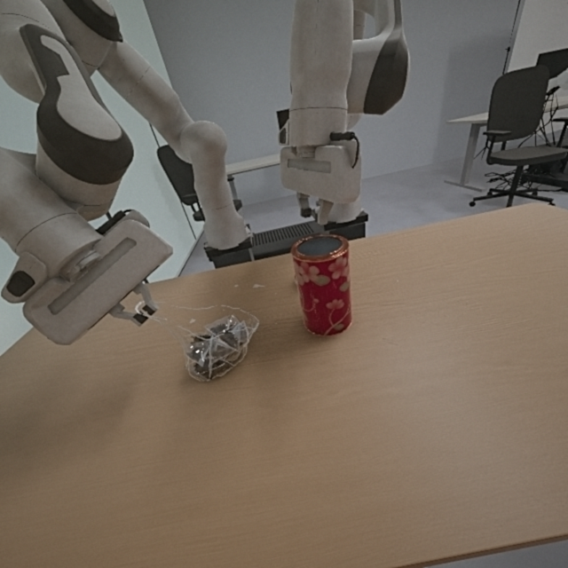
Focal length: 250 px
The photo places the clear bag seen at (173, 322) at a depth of 441 mm.
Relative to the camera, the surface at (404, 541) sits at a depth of 248 mm.
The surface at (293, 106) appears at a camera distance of 365 mm.
